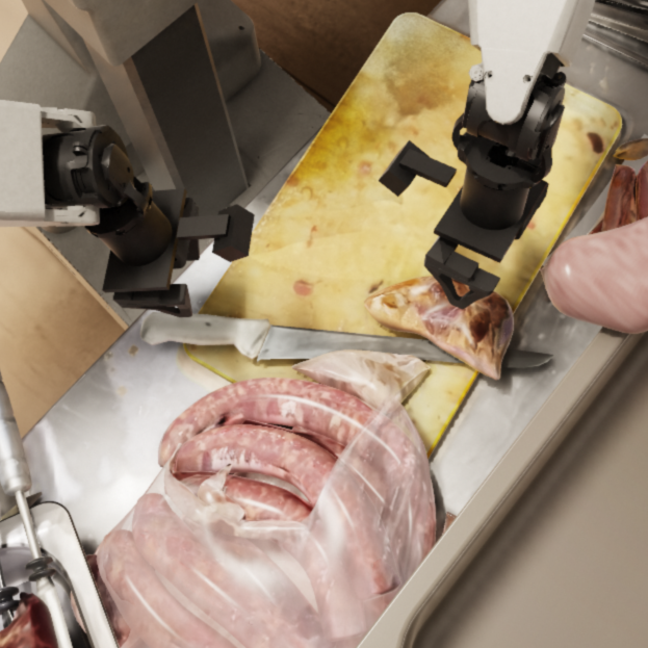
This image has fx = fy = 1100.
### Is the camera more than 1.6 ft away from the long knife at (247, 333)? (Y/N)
Y

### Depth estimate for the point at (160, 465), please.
3.8 ft

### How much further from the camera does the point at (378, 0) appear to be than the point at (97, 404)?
3.5 ft

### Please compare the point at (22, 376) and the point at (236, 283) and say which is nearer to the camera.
the point at (236, 283)

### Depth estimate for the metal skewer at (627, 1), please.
4.2 ft

